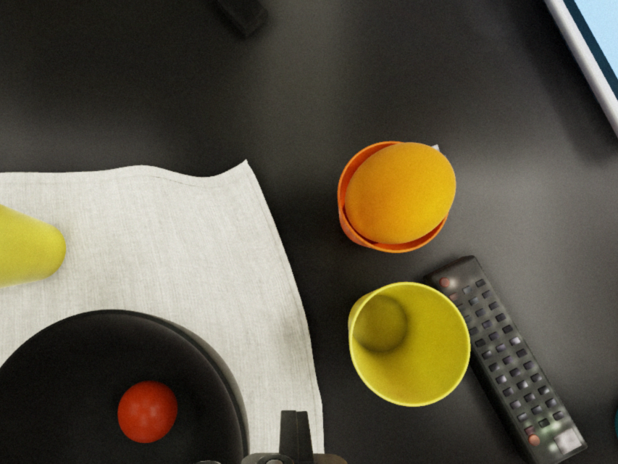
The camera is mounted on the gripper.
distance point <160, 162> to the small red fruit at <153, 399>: 20.8 centimeters
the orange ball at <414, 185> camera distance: 18.9 centimeters
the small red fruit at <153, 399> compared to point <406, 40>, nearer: The small red fruit at <153, 399>
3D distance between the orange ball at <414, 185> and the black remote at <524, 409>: 21.8 centimeters
